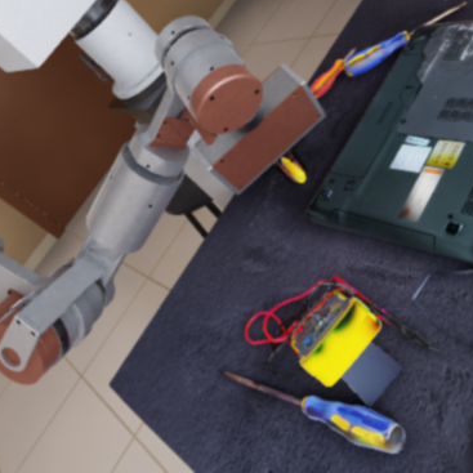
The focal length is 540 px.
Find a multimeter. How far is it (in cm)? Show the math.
Pixel: (347, 335)
Endpoints: (321, 382), (376, 318)
Size in pixels = √((376 − 321)² + (382 − 318)²) = 84 px
Physical size ≈ 7.2 cm
Depth = focal length × physical size / size in pixels = 540 × 7.2 / 84 = 46.3 cm
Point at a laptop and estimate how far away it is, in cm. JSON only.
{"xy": [438, 186], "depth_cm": 58.8}
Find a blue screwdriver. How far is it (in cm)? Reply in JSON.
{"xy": [366, 427], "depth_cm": 47.3}
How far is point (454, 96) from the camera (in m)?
0.65
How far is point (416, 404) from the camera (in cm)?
48.7
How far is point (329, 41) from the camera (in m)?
2.46
